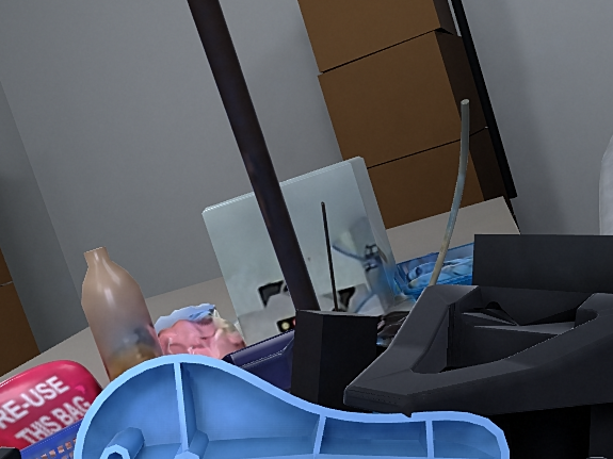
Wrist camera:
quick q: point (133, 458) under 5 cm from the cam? No
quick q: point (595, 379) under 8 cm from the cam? No
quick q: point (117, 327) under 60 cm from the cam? No
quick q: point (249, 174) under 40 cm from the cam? No
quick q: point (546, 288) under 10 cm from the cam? No
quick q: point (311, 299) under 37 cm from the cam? No
